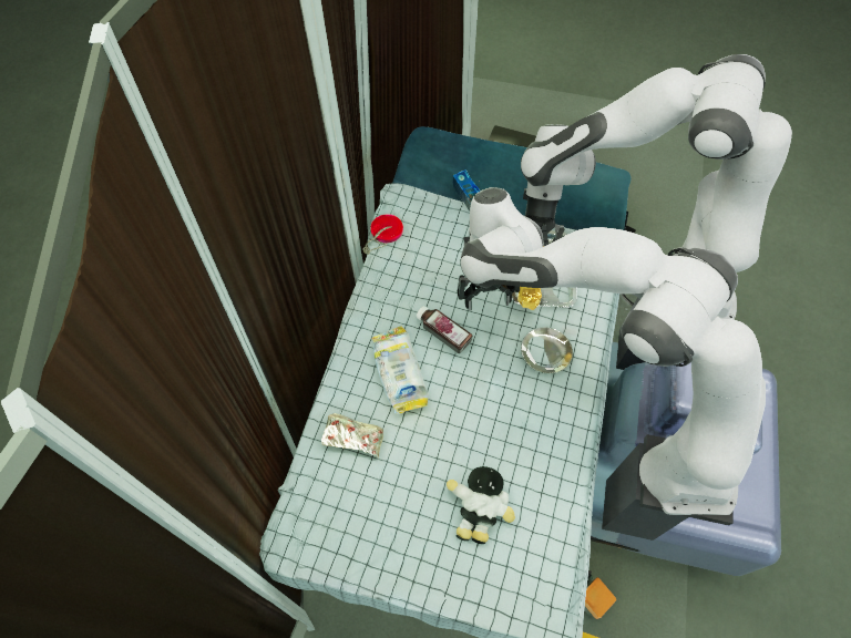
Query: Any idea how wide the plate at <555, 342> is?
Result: 0.13 metres
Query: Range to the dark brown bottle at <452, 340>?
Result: 1.72 metres
